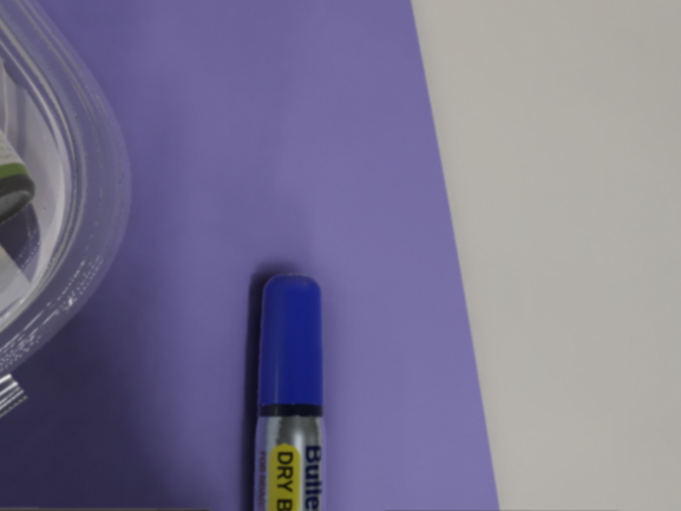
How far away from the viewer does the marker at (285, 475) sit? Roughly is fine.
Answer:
7 inches.
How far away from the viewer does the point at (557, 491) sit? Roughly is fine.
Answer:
9 inches.
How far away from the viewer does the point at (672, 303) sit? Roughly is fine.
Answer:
10 inches.
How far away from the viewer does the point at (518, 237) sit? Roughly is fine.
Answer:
10 inches.
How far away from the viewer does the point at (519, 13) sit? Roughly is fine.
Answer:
11 inches.
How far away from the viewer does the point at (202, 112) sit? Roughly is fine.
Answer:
9 inches.
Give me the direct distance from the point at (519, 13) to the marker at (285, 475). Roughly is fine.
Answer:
7 inches.
